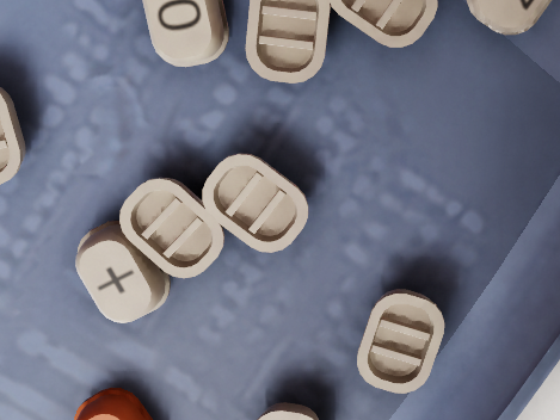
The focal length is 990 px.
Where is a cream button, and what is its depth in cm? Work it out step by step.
Position in the image: (153, 216)
Edge pixels: (135, 190), (209, 264)
Size in pixels = √((209 − 135)² + (264 − 190)²) = 105 px
True size ≈ 1.2 cm
Distance = focal length × true size ÷ size in pixels = 990 × 1.2 ÷ 105 = 11.3 cm
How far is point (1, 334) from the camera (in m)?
0.115
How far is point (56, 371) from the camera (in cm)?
11.6
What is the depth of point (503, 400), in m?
0.110
